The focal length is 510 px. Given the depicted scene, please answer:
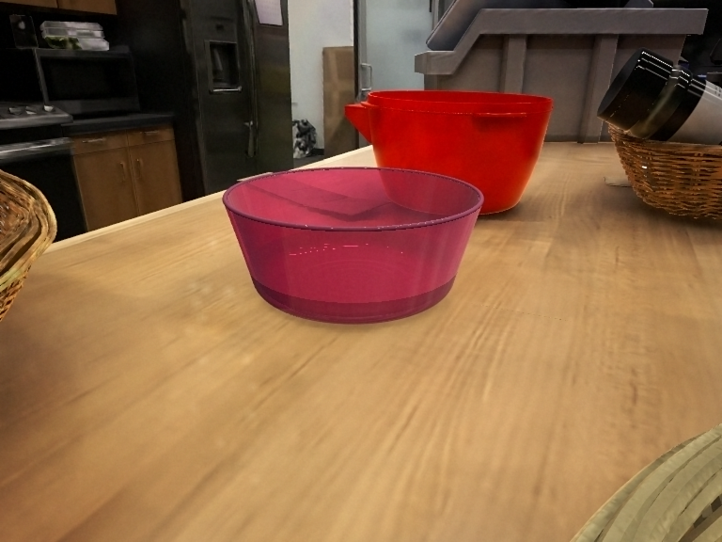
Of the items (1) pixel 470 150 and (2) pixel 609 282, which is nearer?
(2) pixel 609 282

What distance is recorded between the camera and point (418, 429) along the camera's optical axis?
6.10 inches

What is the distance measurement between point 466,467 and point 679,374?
9.7 centimetres

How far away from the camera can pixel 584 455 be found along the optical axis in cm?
14.5

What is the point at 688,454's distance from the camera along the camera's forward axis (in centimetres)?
6.1

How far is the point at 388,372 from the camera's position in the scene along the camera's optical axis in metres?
0.18

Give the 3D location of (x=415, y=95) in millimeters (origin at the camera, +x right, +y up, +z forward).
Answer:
(47, 151, 439)

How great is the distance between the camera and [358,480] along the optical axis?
136mm

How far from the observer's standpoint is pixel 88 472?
0.14m

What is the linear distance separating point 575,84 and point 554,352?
611 millimetres

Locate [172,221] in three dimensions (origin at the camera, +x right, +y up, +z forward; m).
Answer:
(-0.133, 0.035, 0.359)

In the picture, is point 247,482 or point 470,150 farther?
point 470,150

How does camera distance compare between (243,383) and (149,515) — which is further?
(243,383)

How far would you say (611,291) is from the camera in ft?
0.82

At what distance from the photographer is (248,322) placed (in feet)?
0.72

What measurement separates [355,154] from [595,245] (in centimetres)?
37.1

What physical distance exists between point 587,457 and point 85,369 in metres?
0.17
